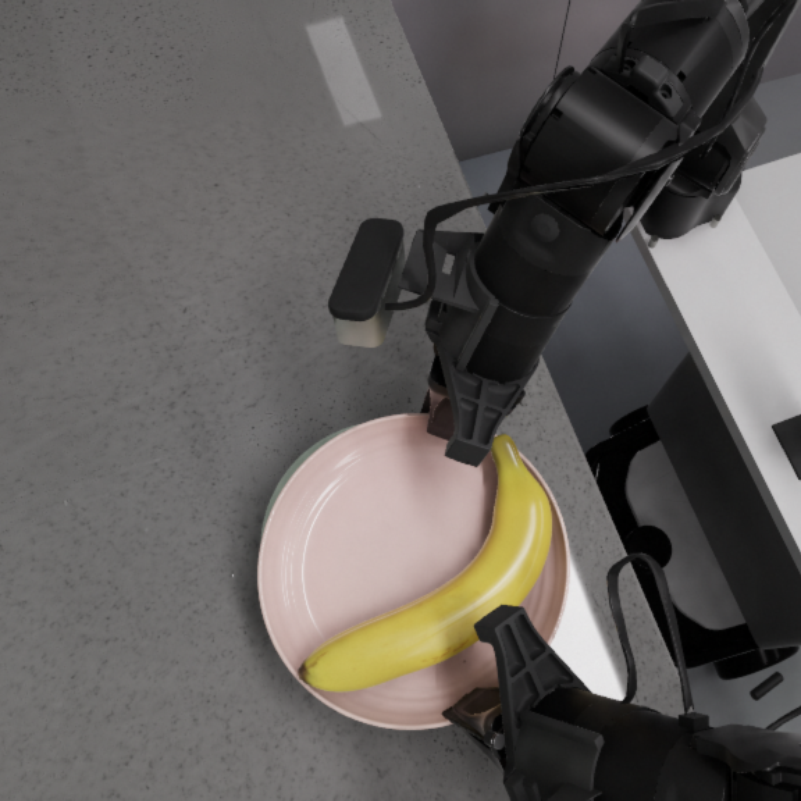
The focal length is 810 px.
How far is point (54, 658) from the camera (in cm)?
58.0
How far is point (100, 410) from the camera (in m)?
0.642
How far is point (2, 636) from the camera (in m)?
0.582
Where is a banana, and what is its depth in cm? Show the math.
Pixel: (460, 600)
Edges: (364, 688), (538, 484)
Size in pixels = sqrt((538 - 364)^2 + (688 - 484)^2) = 268 px
Real size ≈ 15.5 cm
Depth = focal length * real size / size in pixels = 810 * 15.5 / 268 = 46.8 cm
